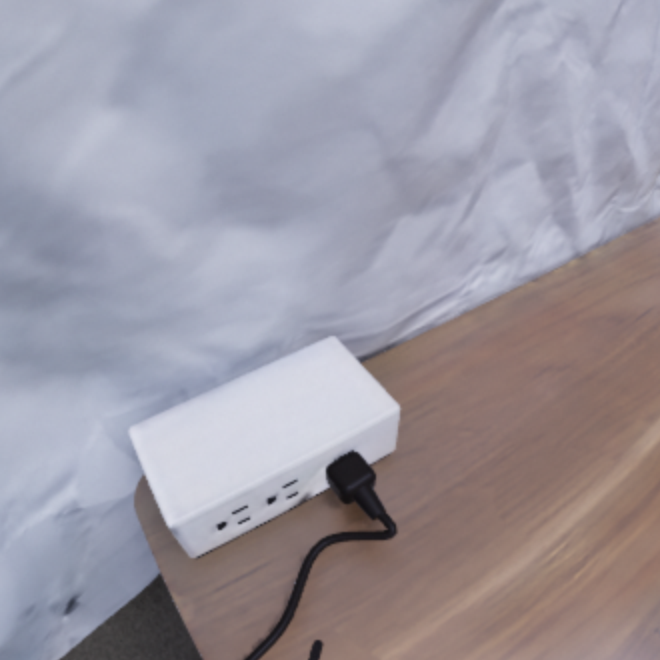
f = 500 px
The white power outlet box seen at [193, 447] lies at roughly 25 centimetres from the camera.
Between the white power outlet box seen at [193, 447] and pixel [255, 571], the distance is 8 centimetres.
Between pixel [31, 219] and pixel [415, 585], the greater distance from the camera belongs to pixel [415, 585].
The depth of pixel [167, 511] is 22 centimetres.
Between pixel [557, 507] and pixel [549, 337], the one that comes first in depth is pixel [557, 507].
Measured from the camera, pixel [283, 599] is 23 centimetres away.
